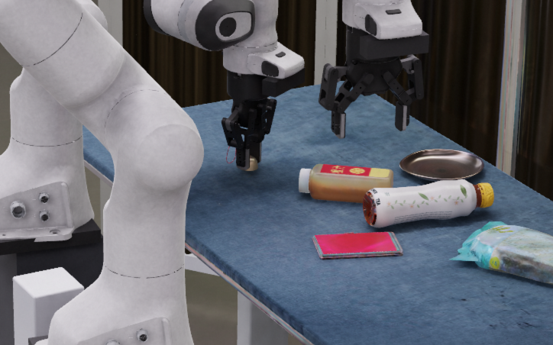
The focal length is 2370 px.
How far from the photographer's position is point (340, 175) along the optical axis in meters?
3.801

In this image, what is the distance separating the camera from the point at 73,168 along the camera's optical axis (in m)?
3.639

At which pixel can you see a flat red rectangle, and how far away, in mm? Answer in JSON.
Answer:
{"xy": [367, 247], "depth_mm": 3638}

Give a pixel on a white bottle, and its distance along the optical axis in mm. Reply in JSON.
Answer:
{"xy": [385, 201], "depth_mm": 3693}

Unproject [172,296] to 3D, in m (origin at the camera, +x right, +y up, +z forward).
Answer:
(-0.141, -0.167, 3.199)

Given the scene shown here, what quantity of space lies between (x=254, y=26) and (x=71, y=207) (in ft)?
1.404

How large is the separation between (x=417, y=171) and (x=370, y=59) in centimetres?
77.1

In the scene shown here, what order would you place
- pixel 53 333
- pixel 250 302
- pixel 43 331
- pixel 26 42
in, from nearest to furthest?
pixel 26 42
pixel 53 333
pixel 43 331
pixel 250 302

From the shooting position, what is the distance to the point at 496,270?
3.575 metres

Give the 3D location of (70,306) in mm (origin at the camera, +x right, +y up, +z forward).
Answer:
(-280, -182, 3224)

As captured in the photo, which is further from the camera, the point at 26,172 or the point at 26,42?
the point at 26,172

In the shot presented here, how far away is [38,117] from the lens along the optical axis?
11.767 ft

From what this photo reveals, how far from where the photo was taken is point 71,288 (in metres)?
3.426

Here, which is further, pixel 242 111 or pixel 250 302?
pixel 250 302

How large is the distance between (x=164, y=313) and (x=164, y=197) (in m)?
0.181

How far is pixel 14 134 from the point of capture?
362.4 cm

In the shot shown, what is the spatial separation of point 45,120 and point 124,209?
50.0 cm

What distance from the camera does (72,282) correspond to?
344.5cm

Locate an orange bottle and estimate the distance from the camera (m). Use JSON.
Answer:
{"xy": [331, 186], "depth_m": 3.808}

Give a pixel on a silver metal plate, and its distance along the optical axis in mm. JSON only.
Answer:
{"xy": [439, 164], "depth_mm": 3974}

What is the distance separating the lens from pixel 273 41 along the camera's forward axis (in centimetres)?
382.6
